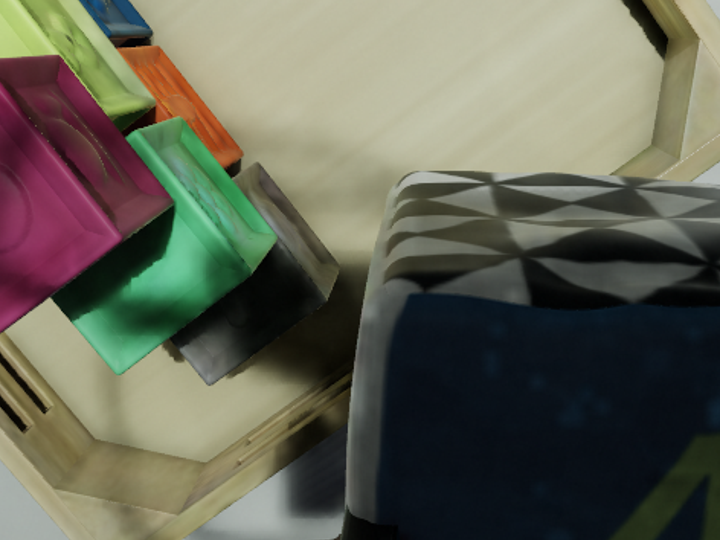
Which one is deeper in the image, the magenta block near (51, 163) or the spot at (368, 38)?
=> The spot at (368, 38)
Compute the depth of the spot at (554, 23) in camera coordinates. (in cm) No need to be exact. Spell it out.
=> Thirty-eight centimetres
Give me the range from the camera to the spot at (191, 473). (in cm) No need to be exact. Spell it out.
=> Forty-two centimetres
what is distance of the spot at (647, 376) to the camera
(in cm) No need to be exact. Spell it out.
=> Twelve centimetres
Depth reading at the spot at (130, 481) in cm? No need to be exact. Spell it out.
=> Forty centimetres
Camera-to-spot at (437, 167) range in cm? No need to be exact. Spell it out.
=> Thirty-nine centimetres
Report the depth value at the spot at (523, 31). (in cm) No need to be exact. Spell it out.
=> Thirty-eight centimetres
What is the direct line distance between the magenta block near (51, 163) and the spot at (437, 167) in cm? No need to be exact. Spell it out.
=> Eighteen centimetres
